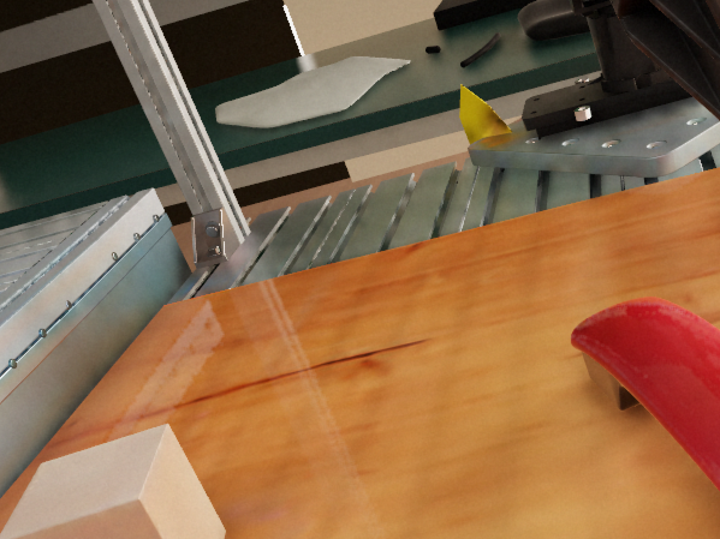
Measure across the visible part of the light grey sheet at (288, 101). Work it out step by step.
Real span ~ 26.6 cm
Endpoints: (223, 123), (407, 64)
Apparent span = sqrt((407 - 223)**2 + (123 - 64)**2) = 193 px
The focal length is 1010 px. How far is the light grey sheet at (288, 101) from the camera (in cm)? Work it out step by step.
Distance = focal length * real span / apparent span = 1010 * 26.6 / 193 = 139.2 cm
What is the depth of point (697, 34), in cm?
31.6
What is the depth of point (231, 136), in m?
1.321
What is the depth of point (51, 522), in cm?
38.5
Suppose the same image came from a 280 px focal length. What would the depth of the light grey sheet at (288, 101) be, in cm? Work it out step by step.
Distance = focal length * real span / apparent span = 280 * 26.6 / 193 = 38.6 cm
